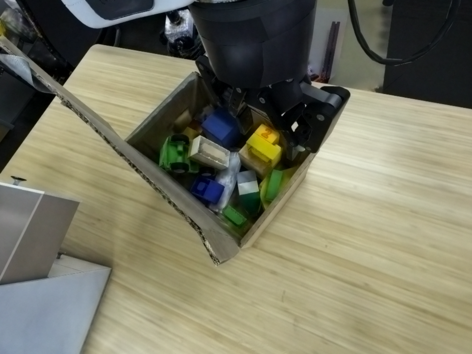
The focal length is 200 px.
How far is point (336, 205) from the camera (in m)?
0.33
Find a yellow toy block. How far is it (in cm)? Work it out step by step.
Position in the image: (262, 151)
Opposite edges: (252, 134), (280, 153)
Span in pixels = sqrt((280 - 252)^2 + (153 - 134)^2) = 34 px
Real span: about 4.9 cm
Distance = focal length * real span / span in pixels = 200 * 4.9 / 34 = 28.8 cm
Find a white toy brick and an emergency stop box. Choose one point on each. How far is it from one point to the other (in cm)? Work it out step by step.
White toy brick: at (202, 156), depth: about 30.9 cm
Emergency stop box: at (177, 27), depth: about 60.5 cm
Gap in the image plane: about 44.1 cm
Depth gap = 60.5 - 30.9 = 29.6 cm
Total distance = sqrt(gap in the image plane^2 + depth gap^2) = sqrt(44.1^2 + 29.6^2) = 53.1 cm
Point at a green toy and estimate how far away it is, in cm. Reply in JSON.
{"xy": [176, 154], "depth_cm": 32.4}
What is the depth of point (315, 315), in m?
0.29
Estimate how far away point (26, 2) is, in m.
0.89
